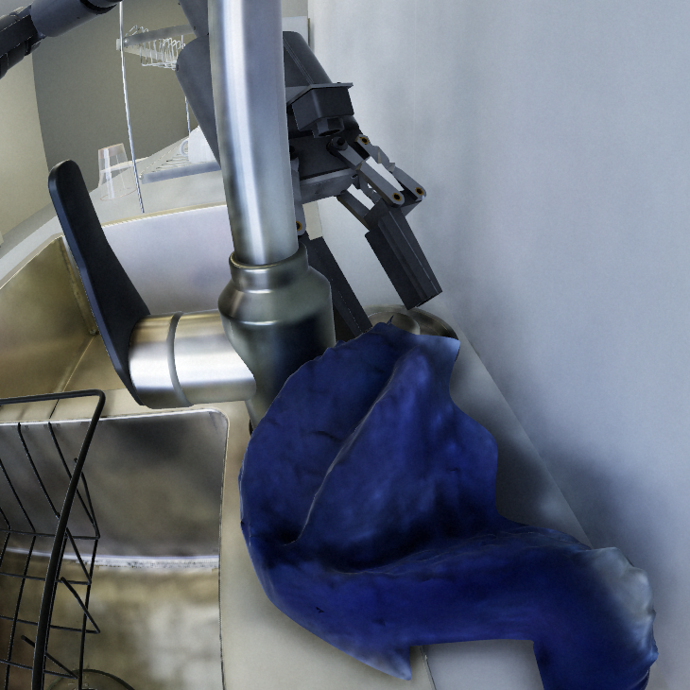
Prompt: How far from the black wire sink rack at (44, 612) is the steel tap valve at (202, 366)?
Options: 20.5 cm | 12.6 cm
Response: 12.6 cm

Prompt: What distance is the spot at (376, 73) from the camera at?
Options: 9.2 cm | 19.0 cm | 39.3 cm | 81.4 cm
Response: 39.3 cm

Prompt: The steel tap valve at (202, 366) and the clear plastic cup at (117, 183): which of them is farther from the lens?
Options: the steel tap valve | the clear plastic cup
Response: the clear plastic cup

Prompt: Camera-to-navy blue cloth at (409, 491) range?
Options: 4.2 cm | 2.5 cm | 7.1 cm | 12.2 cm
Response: 12.2 cm

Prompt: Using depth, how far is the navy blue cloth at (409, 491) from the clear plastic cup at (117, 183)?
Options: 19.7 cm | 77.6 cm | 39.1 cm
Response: 77.6 cm

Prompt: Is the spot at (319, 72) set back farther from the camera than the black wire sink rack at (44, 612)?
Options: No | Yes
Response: Yes

